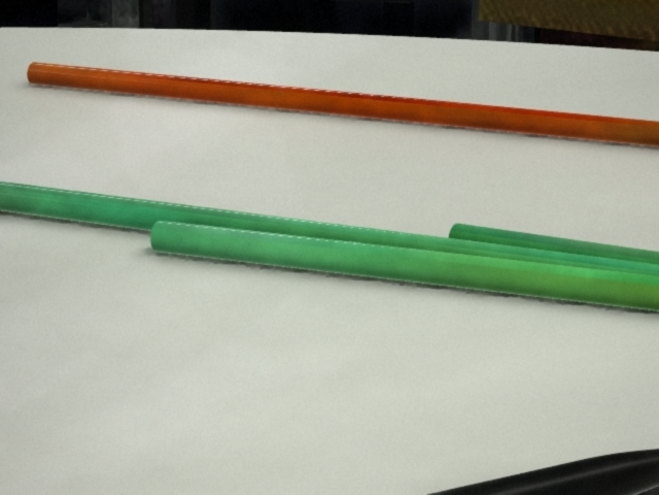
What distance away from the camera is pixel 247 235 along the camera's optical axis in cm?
56.3

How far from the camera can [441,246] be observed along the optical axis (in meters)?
0.556

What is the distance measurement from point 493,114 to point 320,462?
0.325m

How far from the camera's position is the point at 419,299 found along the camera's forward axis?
534 millimetres

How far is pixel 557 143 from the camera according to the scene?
2.347 ft

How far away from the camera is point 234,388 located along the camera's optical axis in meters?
0.466

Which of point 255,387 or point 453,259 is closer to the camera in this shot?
point 255,387

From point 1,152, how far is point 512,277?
223 mm

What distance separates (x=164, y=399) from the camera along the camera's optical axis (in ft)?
1.504

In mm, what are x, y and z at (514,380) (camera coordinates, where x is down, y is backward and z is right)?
(28, -473, 39)

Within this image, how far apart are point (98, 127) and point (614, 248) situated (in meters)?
0.241

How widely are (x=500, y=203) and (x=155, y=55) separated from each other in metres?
0.281

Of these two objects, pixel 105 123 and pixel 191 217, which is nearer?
pixel 191 217

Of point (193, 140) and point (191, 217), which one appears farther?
point (193, 140)

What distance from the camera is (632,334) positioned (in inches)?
19.92

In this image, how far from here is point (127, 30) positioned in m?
0.943

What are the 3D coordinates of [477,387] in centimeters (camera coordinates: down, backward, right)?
(2.9, -46.8, 3.1)
